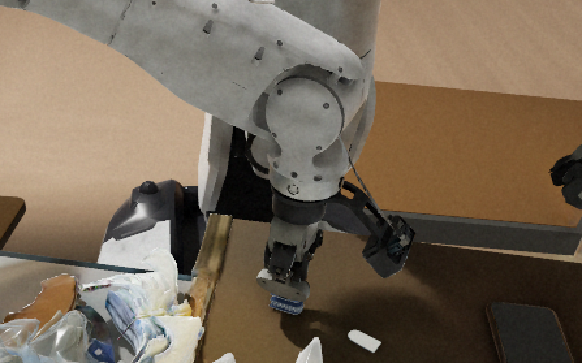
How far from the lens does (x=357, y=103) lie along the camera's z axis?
0.68 metres

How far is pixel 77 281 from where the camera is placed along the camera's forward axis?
0.78 meters

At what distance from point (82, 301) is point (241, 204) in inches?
23.86

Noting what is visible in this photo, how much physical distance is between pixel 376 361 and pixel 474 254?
253 millimetres

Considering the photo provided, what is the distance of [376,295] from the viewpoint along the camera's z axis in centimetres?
87.4

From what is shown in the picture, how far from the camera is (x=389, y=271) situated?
2.416 ft

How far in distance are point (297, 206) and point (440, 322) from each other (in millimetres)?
255

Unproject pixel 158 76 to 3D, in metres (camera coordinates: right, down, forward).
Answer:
(-0.116, -0.092, 0.629)

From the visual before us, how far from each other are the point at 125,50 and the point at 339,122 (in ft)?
0.64

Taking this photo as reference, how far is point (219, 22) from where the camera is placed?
59.6 centimetres

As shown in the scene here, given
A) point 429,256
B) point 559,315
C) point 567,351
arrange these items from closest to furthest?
point 567,351
point 559,315
point 429,256

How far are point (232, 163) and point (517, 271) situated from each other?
618 millimetres

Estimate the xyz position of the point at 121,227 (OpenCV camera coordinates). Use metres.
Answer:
(-0.358, 0.096, 1.512)

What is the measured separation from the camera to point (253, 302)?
84.2 centimetres

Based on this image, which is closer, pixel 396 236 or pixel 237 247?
pixel 396 236

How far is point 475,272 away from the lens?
0.93 meters

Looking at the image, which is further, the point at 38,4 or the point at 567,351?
the point at 567,351

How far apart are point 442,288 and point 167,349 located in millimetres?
391

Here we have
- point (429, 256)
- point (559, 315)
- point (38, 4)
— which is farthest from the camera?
point (429, 256)

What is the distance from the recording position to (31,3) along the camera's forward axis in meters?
0.58

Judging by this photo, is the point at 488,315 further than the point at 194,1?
Yes

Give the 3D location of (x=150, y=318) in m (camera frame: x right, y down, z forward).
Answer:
(-0.142, 0.138, 0.718)

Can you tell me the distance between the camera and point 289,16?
0.65m
